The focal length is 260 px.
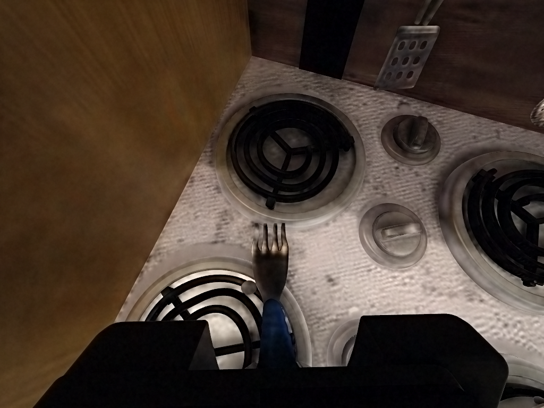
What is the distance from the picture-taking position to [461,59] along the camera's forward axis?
0.210 metres

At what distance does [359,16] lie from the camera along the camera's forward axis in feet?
0.679

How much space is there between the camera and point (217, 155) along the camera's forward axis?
221 mm

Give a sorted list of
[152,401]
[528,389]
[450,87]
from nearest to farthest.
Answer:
1. [152,401]
2. [528,389]
3. [450,87]

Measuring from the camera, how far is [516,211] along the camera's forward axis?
8.08 inches

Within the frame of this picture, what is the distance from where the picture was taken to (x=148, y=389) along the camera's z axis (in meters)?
0.035

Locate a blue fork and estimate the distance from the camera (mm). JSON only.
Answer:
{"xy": [263, 264], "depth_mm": 172}

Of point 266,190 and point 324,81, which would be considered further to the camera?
point 324,81

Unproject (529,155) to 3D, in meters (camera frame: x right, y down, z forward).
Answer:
(0.222, -0.042, 0.221)

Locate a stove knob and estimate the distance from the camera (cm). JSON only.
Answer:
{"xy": [400, 240], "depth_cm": 19.6}

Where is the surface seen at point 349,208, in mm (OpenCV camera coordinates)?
(66, 4, 217)

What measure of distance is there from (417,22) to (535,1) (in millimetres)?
80

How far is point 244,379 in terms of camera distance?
3.6 centimetres

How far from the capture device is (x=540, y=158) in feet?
0.721

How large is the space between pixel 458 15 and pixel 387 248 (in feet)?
0.579

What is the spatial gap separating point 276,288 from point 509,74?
251 mm

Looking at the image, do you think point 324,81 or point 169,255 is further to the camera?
point 324,81

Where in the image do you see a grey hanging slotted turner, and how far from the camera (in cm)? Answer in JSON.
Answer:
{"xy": [384, 84], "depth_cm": 19.0}

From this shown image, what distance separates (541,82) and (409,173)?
11.8 cm

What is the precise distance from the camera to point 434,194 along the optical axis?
22.1cm
